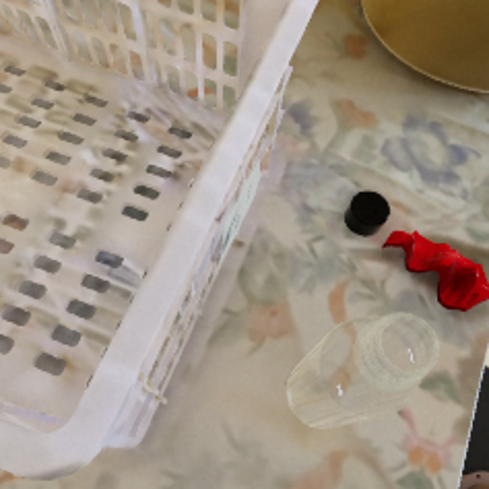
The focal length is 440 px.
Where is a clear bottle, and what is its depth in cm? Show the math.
Position in the image: (327, 395)
Edge pixels: (352, 317), (372, 418)
Apparent size = √((372 − 352)² + (418 − 317)²) = 103 px
Real size ≈ 5.0 cm
Distance from the camera = focal length × real size ÷ apparent size = 440 × 5.0 ÷ 103 = 21.4 cm
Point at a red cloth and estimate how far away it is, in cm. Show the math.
Position in the image: (461, 271)
Edge pixels: (409, 233), (479, 303)
Apparent size = √((479 − 409)² + (303 − 233)²) = 99 px
Real size ≈ 8.4 cm
Distance from the camera = focal length × real size ÷ apparent size = 440 × 8.4 ÷ 99 = 37.3 cm
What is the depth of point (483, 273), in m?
0.382
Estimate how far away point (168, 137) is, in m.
0.400
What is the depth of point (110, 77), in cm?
41.8
